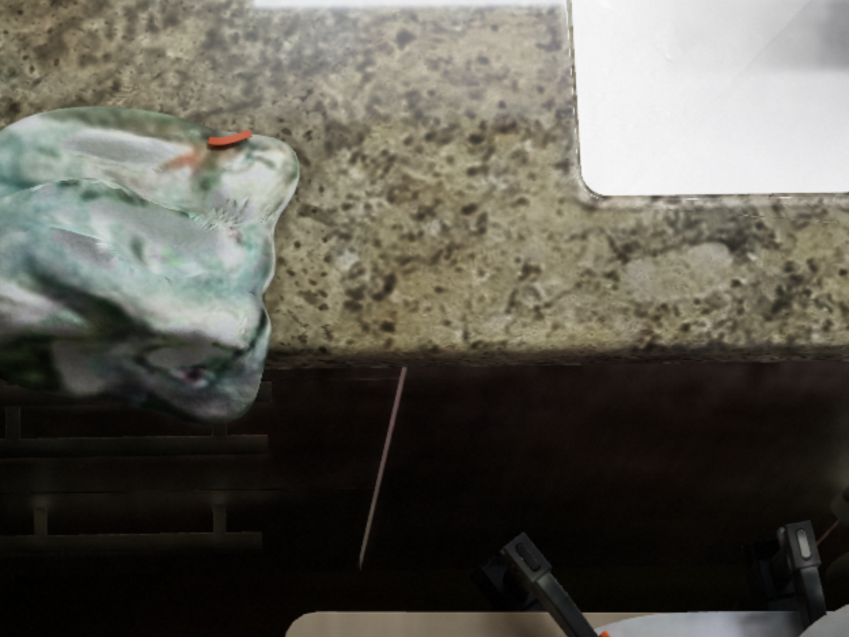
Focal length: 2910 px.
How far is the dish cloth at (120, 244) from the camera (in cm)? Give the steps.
Physical span ≈ 16.9 cm
Edges: (88, 400), (148, 110)
Span in pixels = sqrt((148 - 88)^2 + (400 - 110)^2) = 296 px
Depth = focal length * physical span / span in pixels = 2910 * 16.9 / 296 = 166.1 cm
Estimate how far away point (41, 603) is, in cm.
242.5
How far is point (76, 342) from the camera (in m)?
1.573
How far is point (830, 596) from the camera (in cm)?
245.0
